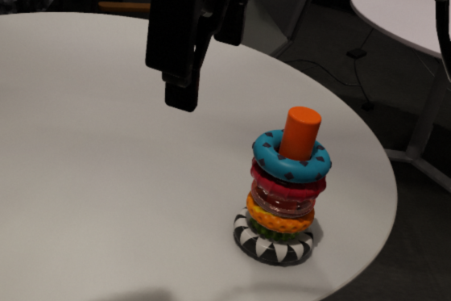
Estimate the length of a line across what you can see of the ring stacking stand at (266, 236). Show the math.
Actual size ~ 10.2 cm
Edges: (233, 226), (310, 250)
Apparent size = sqrt((310 - 233)**2 + (250 - 226)**2) = 81 px
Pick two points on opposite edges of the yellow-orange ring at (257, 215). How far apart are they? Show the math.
Actual size ~ 8.3 cm
Edges: (246, 206), (311, 224)
Apparent size = sqrt((311 - 246)**2 + (224 - 206)**2) = 67 px
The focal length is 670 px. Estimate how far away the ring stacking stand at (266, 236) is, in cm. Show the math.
Depth = focal length * actual size / apparent size = 670 * 10.2 / 81 = 84.4 cm
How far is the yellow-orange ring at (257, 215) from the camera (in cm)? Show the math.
Depth = focal length * actual size / apparent size = 670 * 8.3 / 67 = 83.0 cm
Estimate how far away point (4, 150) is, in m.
0.966
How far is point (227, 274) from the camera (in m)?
0.811
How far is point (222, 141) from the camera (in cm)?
108.7
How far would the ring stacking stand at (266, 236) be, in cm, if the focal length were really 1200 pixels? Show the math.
Depth = focal length * actual size / apparent size = 1200 * 10.2 / 81 = 151.1 cm
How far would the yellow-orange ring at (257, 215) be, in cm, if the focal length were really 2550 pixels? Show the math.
Depth = focal length * actual size / apparent size = 2550 * 8.3 / 67 = 315.9 cm
